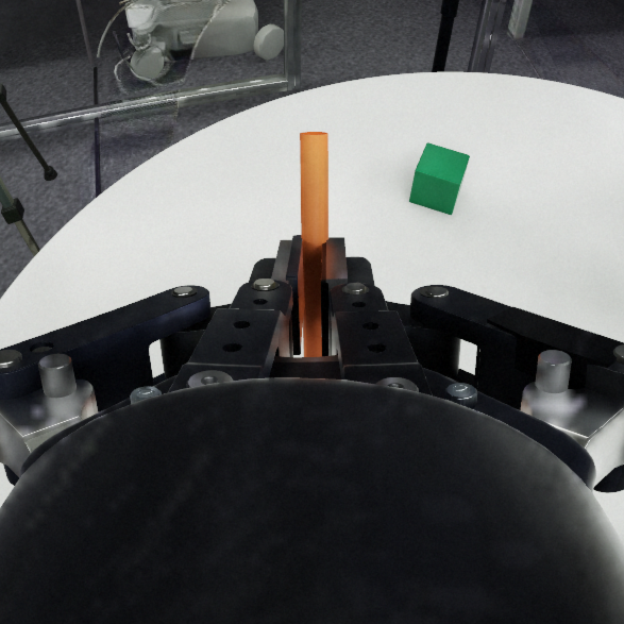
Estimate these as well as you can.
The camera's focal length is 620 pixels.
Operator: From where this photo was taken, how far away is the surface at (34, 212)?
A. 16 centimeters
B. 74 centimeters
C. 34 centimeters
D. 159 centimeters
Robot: D
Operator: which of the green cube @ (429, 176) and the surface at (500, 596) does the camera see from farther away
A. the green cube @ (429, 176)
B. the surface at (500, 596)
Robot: A
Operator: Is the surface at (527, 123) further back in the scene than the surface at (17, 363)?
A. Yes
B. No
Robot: A
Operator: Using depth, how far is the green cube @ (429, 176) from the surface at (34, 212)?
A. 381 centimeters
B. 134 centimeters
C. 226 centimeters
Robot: B
